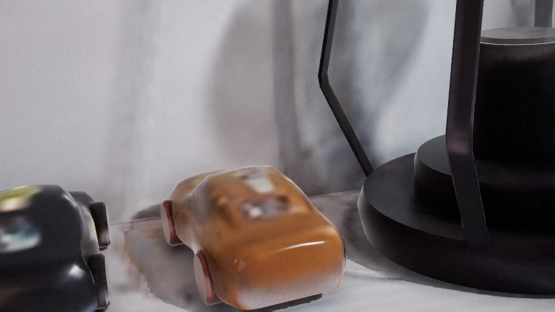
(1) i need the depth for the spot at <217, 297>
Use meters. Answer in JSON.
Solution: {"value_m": 0.190}
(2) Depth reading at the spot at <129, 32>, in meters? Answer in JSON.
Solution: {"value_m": 0.245}
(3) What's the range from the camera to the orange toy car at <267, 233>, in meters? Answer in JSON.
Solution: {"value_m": 0.186}
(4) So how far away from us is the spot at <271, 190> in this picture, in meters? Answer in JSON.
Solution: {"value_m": 0.201}
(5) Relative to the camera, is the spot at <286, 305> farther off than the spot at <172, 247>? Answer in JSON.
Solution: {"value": false}
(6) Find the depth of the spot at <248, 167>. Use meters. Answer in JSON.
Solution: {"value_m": 0.215}
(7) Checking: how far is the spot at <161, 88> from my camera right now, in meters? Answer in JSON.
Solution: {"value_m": 0.252}
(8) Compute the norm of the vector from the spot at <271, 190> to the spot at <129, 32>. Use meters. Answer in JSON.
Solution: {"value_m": 0.083}
